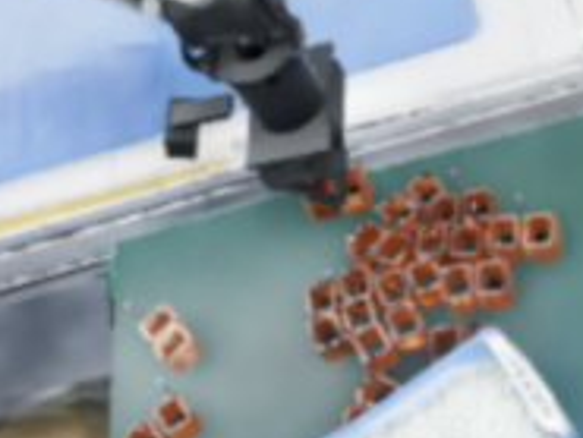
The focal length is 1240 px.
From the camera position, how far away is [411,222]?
971mm

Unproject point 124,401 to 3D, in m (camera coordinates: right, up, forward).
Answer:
(-0.134, -0.147, 1.008)

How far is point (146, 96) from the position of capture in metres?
1.169

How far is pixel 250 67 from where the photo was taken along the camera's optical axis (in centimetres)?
87.1

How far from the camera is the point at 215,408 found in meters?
0.972

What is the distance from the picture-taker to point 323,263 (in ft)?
3.302

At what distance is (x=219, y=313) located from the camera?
1019 mm

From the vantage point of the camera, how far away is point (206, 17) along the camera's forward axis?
2.686ft

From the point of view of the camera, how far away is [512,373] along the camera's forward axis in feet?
2.710

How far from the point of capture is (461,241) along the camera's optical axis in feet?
3.143

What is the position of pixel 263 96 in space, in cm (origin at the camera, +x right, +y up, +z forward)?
(-1.9, 8.6, 88.1)
